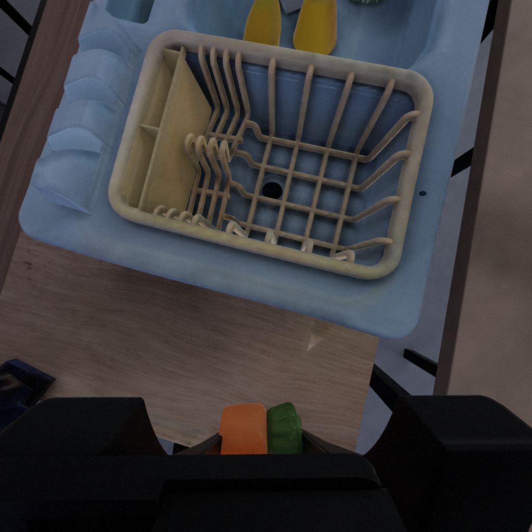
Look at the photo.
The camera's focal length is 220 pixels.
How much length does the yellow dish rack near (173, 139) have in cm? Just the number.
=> 18.2
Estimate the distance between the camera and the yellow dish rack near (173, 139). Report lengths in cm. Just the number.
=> 15.4
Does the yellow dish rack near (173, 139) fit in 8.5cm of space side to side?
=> No.
